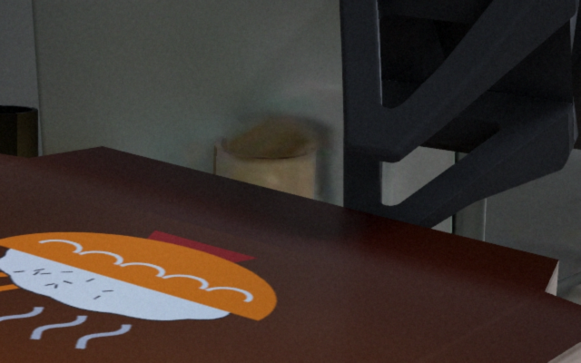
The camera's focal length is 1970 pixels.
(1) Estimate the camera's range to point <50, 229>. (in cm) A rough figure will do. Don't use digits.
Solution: fifty centimetres
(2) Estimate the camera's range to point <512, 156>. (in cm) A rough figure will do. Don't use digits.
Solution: fifty-four centimetres
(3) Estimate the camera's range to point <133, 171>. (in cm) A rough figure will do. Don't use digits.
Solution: fifty-five centimetres
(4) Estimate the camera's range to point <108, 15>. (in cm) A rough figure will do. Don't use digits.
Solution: one hundred seventy-one centimetres
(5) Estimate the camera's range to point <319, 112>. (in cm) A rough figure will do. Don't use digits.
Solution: one hundred sixty-nine centimetres
